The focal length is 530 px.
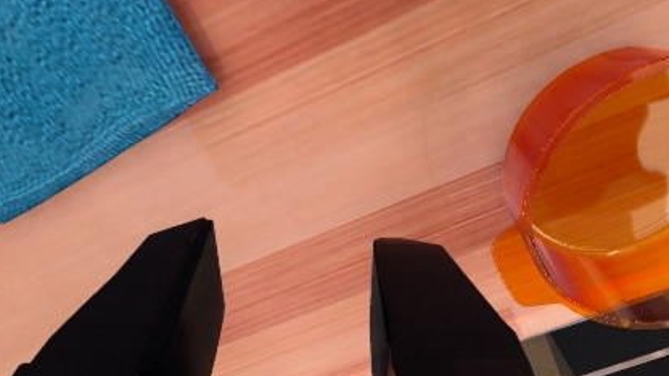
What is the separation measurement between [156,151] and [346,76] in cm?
7.2

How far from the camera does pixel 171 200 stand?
0.19m

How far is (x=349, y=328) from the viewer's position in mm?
217

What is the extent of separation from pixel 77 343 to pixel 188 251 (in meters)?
0.02

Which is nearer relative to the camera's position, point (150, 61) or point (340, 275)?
point (150, 61)

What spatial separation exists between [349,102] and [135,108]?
0.07 m

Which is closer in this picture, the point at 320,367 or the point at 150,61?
the point at 150,61

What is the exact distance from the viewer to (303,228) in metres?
0.20

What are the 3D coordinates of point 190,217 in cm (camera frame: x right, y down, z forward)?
(-5.4, 1.1, 19.7)

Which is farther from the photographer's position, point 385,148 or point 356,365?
point 356,365

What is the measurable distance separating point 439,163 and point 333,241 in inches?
1.94

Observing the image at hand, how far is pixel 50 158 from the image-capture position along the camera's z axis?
0.578 ft

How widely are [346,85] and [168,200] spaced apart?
0.255 ft

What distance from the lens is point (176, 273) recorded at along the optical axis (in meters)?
0.08

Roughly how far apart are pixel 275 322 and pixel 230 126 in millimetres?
84

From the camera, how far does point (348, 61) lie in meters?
0.17

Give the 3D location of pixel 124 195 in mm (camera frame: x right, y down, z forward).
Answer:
(-77, 3, 193)

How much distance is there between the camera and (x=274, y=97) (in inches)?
7.03

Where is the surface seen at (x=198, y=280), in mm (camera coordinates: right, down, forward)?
(-22, 15, 84)

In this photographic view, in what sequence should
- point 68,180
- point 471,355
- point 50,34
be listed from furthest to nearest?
point 68,180
point 50,34
point 471,355

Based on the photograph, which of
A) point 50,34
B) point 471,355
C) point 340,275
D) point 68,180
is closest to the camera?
point 471,355

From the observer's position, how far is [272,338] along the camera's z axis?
0.22 m

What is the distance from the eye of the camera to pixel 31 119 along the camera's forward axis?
0.17 meters
